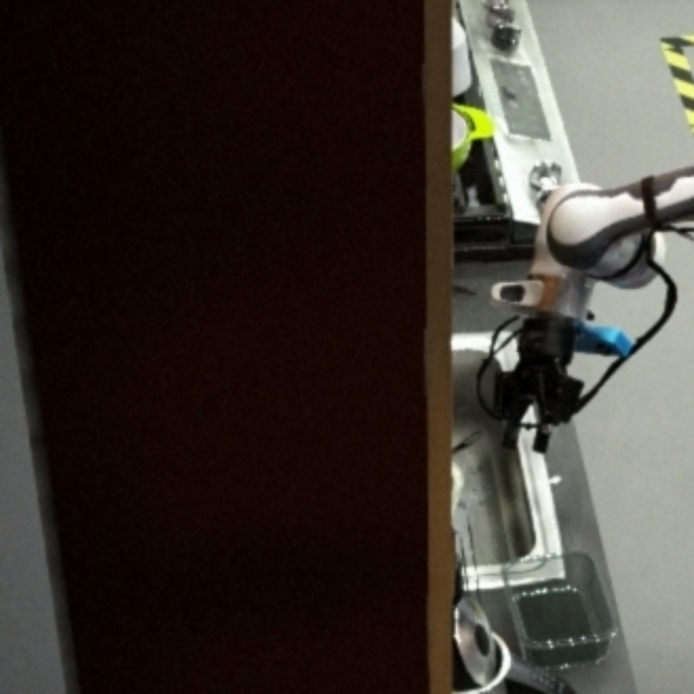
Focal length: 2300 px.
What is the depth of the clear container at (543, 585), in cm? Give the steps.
Actual span ≈ 13.0 cm
Edges: (514, 622), (609, 596)
Span in pixels = √((609 - 514)² + (622 - 596)²) = 98 px
Distance from the camera = focal length × actual span / span in pixels = 2300 × 13.0 / 98 = 305.1 cm
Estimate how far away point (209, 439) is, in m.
1.70
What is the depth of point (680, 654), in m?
4.19
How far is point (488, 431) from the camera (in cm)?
350.9
